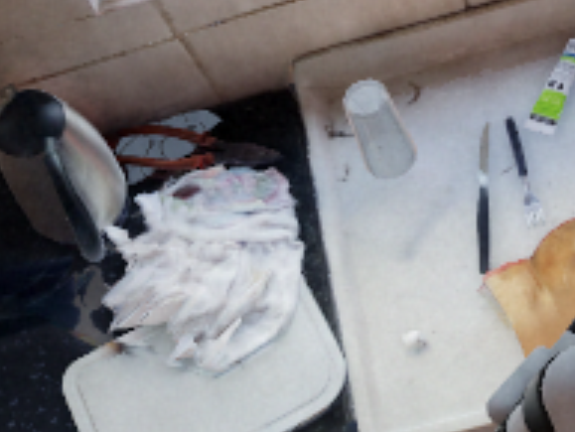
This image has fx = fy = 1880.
The distance between the camera and the white towel at column 204, row 236 comes out to 8 ft.
The real-world distance between the surface at column 251, row 397 and the clear drinking glass at column 379, row 147 is approximately 1 ft.
The surface at column 242, row 275 is at a depth of 7 ft.
The camera depth at the clear drinking glass at column 379, row 147 is 7 ft.
